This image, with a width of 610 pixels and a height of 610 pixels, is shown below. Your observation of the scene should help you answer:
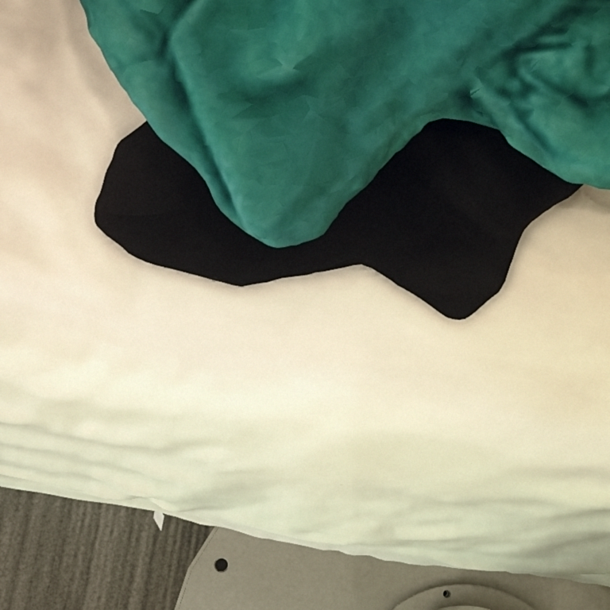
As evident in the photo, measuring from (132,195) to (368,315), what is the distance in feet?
0.488

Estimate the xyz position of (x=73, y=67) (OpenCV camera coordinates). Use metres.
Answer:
(-0.136, -0.140, 0.672)

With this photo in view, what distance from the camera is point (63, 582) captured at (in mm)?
1243

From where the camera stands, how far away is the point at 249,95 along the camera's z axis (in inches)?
22.47

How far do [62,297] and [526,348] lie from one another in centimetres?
26.4

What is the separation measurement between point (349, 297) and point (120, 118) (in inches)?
6.62

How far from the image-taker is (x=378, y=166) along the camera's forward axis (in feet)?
1.938

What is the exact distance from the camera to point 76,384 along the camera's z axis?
666mm

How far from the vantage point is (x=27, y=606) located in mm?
1238

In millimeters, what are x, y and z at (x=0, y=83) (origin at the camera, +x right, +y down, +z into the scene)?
(-179, -130, 670)

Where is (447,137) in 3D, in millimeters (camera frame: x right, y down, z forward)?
(79, -93, 634)

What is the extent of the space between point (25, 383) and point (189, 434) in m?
0.101

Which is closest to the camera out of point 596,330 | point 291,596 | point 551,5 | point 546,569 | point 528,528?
point 551,5

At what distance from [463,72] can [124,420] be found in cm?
28.4

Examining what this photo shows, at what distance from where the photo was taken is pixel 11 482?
878 mm

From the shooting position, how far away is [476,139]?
2.080 feet

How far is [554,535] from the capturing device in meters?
0.749

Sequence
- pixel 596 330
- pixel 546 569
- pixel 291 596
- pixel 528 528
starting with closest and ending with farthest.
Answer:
pixel 596 330 → pixel 528 528 → pixel 546 569 → pixel 291 596

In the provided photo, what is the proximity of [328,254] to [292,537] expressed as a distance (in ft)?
1.042

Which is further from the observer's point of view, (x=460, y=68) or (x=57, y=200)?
(x=57, y=200)

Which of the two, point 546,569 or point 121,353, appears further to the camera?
point 546,569

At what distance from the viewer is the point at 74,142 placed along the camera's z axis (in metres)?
0.658
